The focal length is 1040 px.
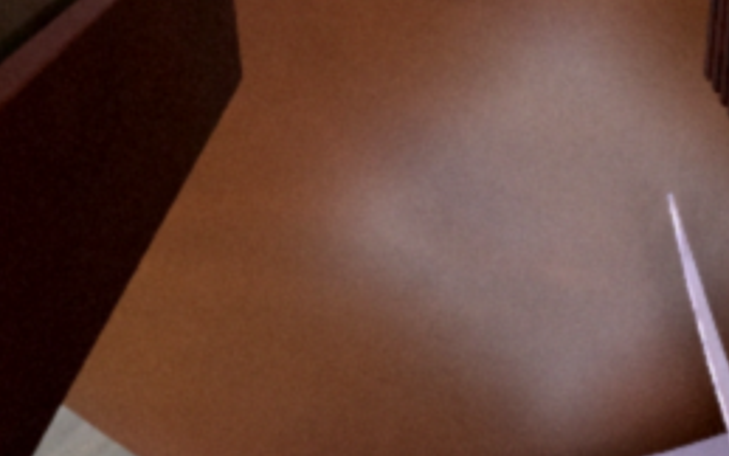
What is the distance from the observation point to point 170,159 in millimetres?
96

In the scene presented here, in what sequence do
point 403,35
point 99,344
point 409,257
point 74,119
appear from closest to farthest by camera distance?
point 74,119, point 403,35, point 409,257, point 99,344

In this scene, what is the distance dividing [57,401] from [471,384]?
0.544 ft

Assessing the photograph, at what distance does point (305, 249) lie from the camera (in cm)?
22.0

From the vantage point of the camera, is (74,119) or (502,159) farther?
(502,159)

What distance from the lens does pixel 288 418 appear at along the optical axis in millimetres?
244

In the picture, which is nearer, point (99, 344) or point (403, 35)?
point (403, 35)

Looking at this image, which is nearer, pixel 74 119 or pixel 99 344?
pixel 74 119

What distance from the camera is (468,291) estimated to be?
218 mm

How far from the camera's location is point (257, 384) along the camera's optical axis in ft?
0.790

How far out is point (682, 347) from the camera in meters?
0.215

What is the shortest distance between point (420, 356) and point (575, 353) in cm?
3.4

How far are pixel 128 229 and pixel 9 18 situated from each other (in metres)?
0.019

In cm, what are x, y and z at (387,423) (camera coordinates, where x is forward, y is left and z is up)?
(23.9, -0.5, -4.4)

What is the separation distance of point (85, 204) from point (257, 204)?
5.58 inches

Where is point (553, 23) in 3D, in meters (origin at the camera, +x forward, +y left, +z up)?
(0.186, -0.035, 0.037)

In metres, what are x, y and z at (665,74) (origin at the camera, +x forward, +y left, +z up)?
(0.186, -0.056, 0.028)

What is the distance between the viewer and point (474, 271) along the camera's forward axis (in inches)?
8.48

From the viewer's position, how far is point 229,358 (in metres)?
0.239

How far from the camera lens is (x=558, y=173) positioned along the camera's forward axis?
20.1cm

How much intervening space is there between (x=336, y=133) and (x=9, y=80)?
0.462ft

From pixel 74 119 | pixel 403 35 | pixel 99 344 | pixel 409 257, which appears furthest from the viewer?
pixel 99 344
